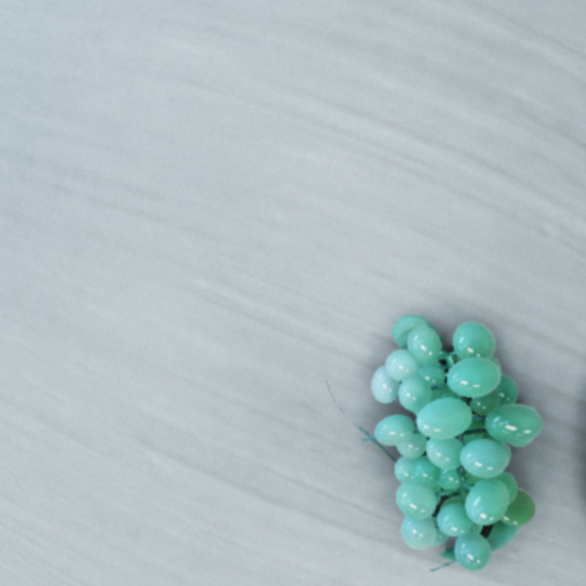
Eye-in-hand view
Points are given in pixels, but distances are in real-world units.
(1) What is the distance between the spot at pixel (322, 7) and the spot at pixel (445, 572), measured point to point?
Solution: 11.1 inches
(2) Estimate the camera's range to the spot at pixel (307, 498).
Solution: 9.0 inches
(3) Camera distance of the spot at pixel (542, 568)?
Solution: 8.3 inches
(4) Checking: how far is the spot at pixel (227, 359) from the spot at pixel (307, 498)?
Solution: 3.1 inches
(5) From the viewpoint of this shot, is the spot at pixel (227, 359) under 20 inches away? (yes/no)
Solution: yes
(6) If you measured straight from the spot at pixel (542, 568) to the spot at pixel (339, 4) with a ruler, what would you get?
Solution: 11.6 inches
